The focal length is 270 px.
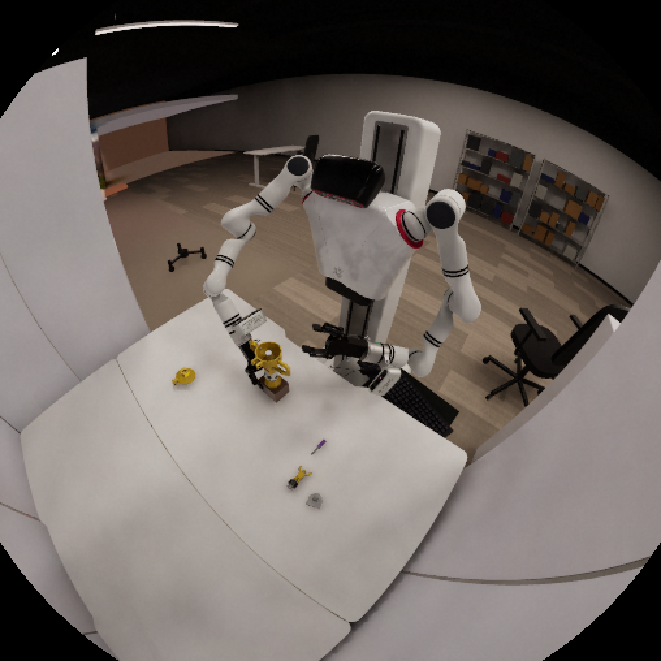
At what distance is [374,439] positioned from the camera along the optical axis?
74.2 cm

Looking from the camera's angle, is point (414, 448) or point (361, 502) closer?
point (361, 502)

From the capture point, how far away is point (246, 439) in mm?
709

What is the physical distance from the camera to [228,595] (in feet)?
1.277

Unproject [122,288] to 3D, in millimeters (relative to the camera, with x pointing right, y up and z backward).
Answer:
(-794, 162, -814)

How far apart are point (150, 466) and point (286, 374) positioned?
508 mm

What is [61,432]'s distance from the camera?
1.881ft

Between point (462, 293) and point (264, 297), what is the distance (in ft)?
6.413

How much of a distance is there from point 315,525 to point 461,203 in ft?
2.789

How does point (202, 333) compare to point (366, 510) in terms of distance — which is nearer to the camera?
point (366, 510)

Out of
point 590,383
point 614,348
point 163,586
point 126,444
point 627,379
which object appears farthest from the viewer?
point 126,444

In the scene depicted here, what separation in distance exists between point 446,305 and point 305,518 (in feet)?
2.228

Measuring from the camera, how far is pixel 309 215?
0.748m

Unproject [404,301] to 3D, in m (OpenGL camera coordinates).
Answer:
(0.684, 0.272, -2.444)

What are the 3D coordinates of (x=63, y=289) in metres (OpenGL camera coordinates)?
(-0.902, 0.138, -0.586)

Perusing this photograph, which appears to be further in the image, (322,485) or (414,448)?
(414,448)

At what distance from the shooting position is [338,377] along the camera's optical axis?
89.0 centimetres

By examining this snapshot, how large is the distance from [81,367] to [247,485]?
0.825 m

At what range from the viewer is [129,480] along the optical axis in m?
0.546

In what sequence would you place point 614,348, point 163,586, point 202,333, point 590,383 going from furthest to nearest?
point 202,333, point 163,586, point 590,383, point 614,348

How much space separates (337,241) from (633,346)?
70.4 cm

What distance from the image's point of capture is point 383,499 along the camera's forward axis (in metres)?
0.614

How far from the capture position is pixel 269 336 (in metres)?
0.998
